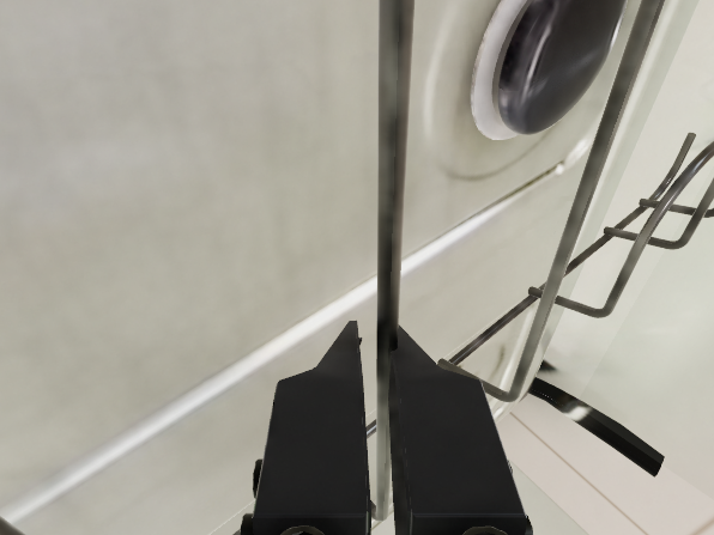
The dark wire stove grate at <635, 43> from the small black disc at <573, 20>, distance? Write numbers in words.
Answer:
ten centimetres
what depth is the small black disc at <573, 20> at
Write numbers in words.
Answer:
nineteen centimetres
How far is the spot at <101, 473> to the spot at <609, 168>? Write numbers in words.
Answer:
twenty-eight centimetres
camera to the dark wire stove grate at <635, 43> distance pls
Write numbers in words.
Answer:
ten centimetres
